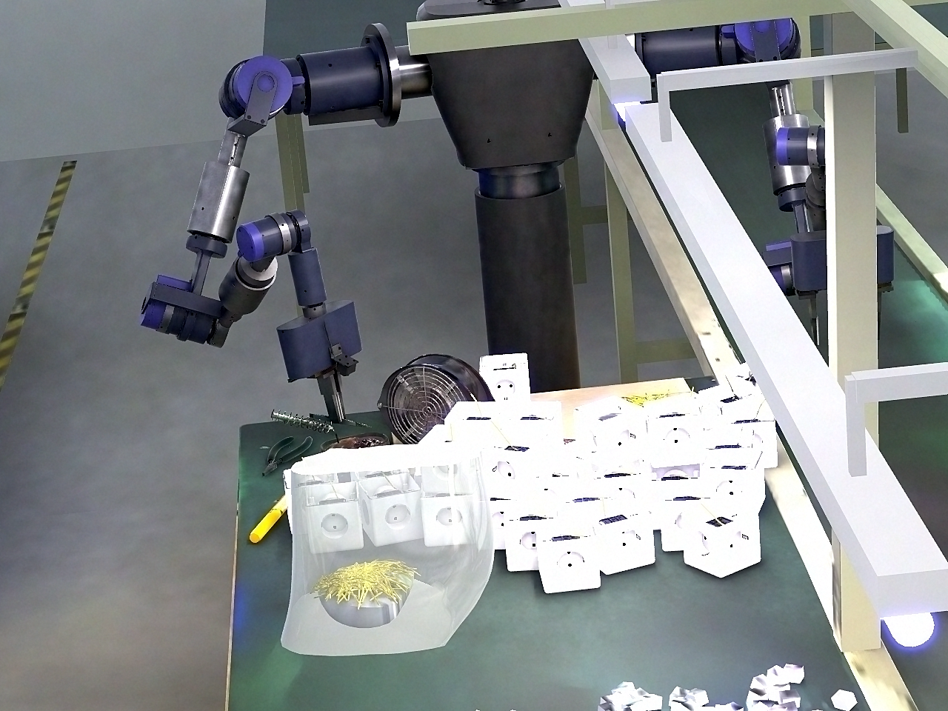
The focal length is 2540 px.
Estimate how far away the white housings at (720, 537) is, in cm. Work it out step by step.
Real size ≈ 10.4 cm
Edges: (682, 540), (759, 535)
Apparent size = √((759 − 682)² + (540 − 535)²) = 77 px
Distance from the camera = focal length × real size ÷ apparent size = 2540 × 10.4 ÷ 77 = 343.1 cm
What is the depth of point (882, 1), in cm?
266.2
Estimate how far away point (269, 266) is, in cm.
405.6
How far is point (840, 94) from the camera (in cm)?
293.9
